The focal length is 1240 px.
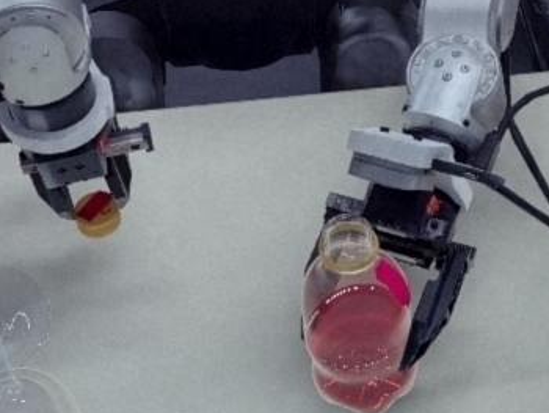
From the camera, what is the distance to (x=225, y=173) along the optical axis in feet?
2.851

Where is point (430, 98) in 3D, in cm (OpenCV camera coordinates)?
(9.4, -6.5, 74.9)

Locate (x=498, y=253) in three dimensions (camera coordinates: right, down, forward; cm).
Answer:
(14.9, 3.1, 82.8)

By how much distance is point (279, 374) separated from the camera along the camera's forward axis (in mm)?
775

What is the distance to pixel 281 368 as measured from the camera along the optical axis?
778mm

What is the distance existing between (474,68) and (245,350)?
0.226 meters

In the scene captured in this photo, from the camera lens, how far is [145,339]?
0.790 metres

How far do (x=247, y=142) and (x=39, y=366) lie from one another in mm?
223

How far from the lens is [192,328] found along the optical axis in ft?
2.608

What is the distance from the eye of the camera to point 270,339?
31.10 inches

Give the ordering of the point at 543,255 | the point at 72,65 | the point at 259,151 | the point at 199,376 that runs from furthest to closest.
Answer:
1. the point at 259,151
2. the point at 543,255
3. the point at 199,376
4. the point at 72,65

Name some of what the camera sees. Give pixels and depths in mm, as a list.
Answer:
- yellow bottle cap (101, 214): 786 mm

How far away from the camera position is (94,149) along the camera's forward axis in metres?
0.699

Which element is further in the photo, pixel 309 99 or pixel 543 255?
pixel 309 99

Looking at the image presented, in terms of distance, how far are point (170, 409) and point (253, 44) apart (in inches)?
15.40

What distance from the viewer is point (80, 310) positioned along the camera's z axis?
2.636 ft

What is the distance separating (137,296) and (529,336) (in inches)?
10.00

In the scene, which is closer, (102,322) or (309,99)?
(102,322)
